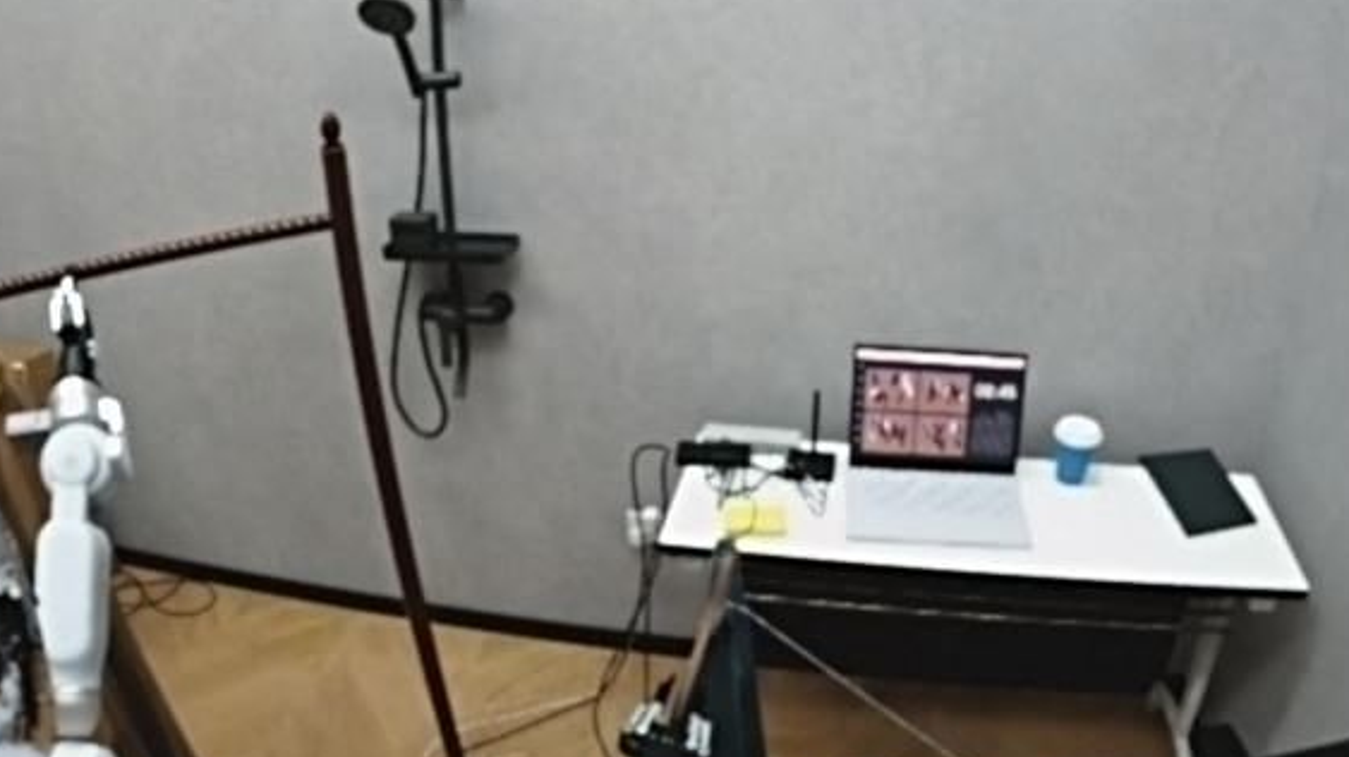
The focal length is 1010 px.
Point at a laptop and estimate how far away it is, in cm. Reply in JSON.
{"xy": [890, 415], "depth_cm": 194.3}
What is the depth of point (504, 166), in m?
2.04
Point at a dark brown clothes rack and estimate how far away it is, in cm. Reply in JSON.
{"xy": [382, 453], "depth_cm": 145.2}
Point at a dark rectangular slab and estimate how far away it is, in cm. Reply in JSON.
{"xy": [1194, 501], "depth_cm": 188.9}
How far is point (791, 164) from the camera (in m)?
1.97
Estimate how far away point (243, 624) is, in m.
2.59
